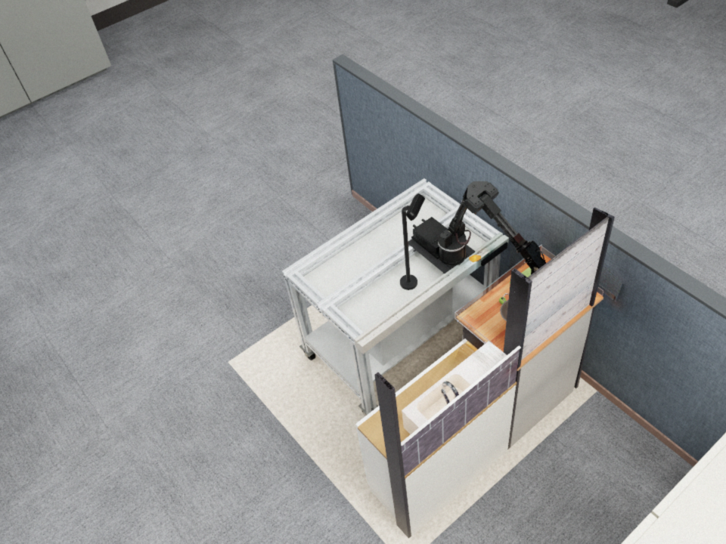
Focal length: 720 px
**Compute the norm of the vector from the spot at pixel (177,530) to the spot at pixel (134,357). Answer in meters.**
0.77

**Tell me the distance from the viewpoint to the spot at pixel (316,467). Answer in meters.**
2.54

**Need depth of the spot at pixel (289,407) from the camera. Answer in meters.**
2.71

**How far is the spot at pixel (708,240) located from the spot at pixel (316,467) (meters)?**
1.91

**The spot at pixel (642,157) or the spot at pixel (134,357), farther from camera?**
spot at pixel (642,157)

**Camera distance of the spot at pixel (177,530) (meters)?**
2.45

